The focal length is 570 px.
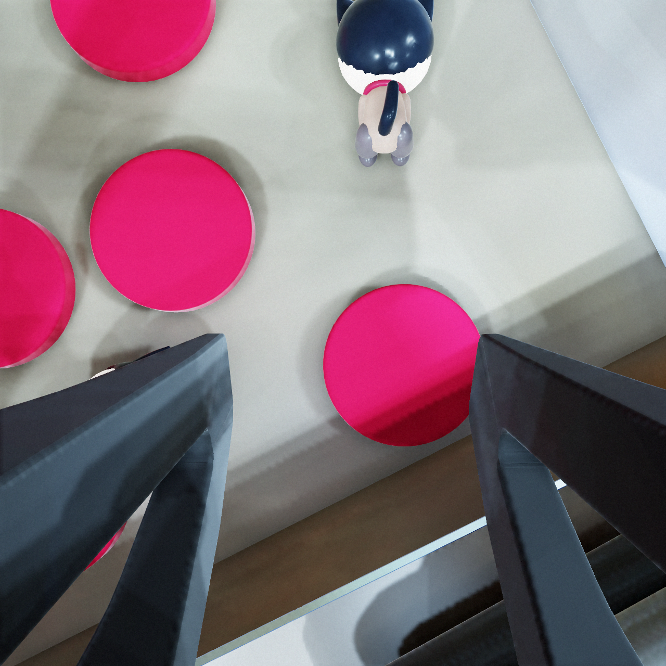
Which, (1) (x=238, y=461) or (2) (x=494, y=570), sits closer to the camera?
(1) (x=238, y=461)

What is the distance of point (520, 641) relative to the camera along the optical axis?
0.212 feet

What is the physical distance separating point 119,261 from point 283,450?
70 mm

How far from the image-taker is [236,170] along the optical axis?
0.166 metres

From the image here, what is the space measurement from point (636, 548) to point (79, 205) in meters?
0.465

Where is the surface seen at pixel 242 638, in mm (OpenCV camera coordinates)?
(-19, 63, 118)

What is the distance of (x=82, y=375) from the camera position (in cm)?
16.6

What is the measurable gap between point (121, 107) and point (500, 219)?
11.4 centimetres

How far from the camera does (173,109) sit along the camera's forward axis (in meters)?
0.166

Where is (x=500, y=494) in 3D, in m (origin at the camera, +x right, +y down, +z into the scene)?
(0.020, 0.020, 0.070)

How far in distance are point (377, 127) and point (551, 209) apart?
0.057 meters

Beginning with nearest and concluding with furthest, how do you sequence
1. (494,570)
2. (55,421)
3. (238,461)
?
(55,421) < (238,461) < (494,570)

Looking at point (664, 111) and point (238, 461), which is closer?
point (664, 111)

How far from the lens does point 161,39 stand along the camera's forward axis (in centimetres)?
15.9

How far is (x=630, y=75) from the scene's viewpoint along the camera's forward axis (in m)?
0.144

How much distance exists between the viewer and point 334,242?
166mm

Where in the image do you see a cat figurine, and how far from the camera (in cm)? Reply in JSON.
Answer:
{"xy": [382, 66], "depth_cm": 14.7}

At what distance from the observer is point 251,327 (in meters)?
0.166
